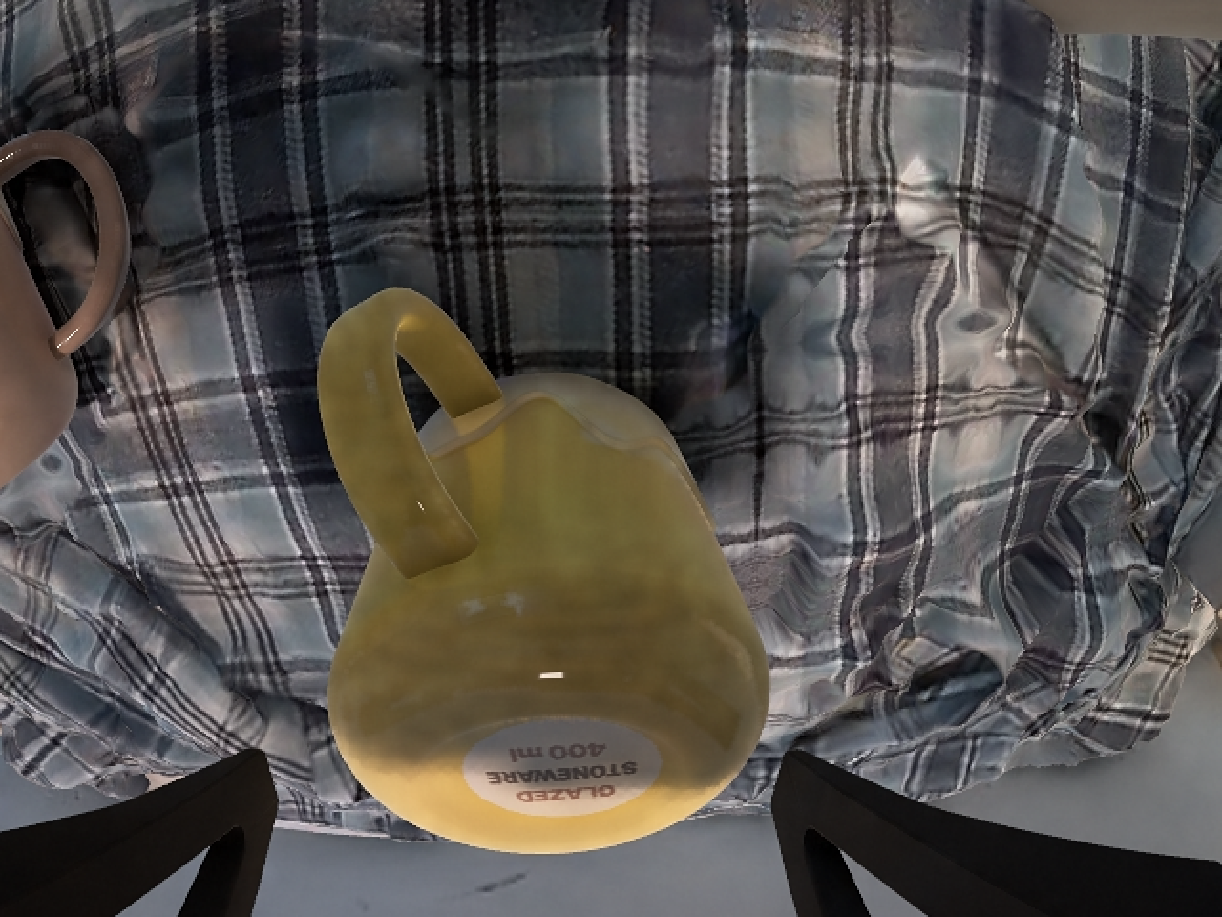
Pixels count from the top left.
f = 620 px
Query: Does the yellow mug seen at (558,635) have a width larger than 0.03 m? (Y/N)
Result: Y
